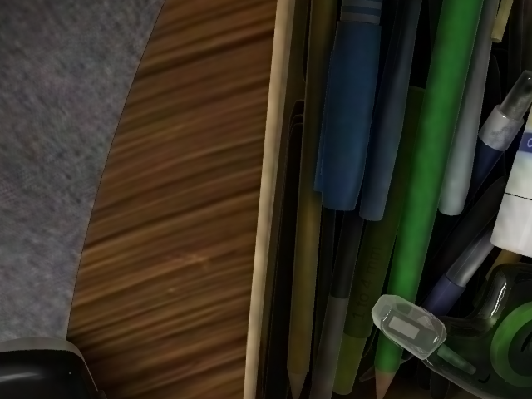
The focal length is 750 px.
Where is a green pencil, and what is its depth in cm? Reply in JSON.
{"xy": [459, 22], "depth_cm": 19.7}
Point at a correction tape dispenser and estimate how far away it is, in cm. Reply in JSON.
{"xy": [526, 306], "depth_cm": 24.6}
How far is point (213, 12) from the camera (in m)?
0.25
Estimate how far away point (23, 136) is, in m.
0.71
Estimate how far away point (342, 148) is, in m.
0.21
